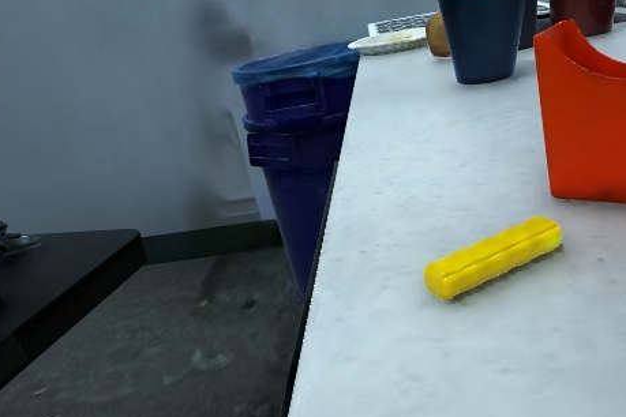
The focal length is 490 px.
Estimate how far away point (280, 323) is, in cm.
172.2
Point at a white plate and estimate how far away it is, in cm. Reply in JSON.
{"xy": [368, 48], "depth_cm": 83.8}
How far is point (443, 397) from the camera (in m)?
0.123
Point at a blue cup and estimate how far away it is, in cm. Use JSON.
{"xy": [497, 29], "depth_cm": 43.0}
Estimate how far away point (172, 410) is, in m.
1.422
